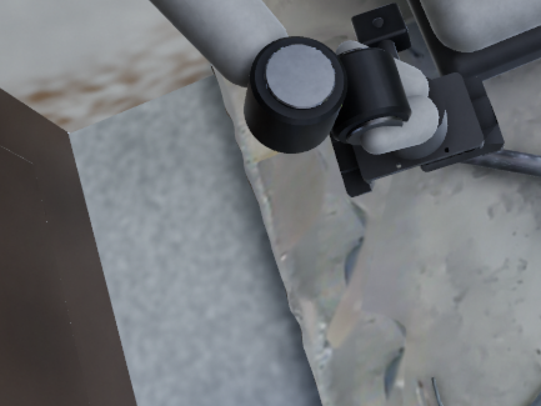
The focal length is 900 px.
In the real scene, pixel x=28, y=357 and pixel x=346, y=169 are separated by 15 in, point to point.
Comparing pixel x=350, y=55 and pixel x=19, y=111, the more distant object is pixel x=19, y=111.
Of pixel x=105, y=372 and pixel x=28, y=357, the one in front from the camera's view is pixel x=28, y=357.
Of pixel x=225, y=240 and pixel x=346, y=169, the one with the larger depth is pixel x=225, y=240.
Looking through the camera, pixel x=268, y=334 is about 45 in away.
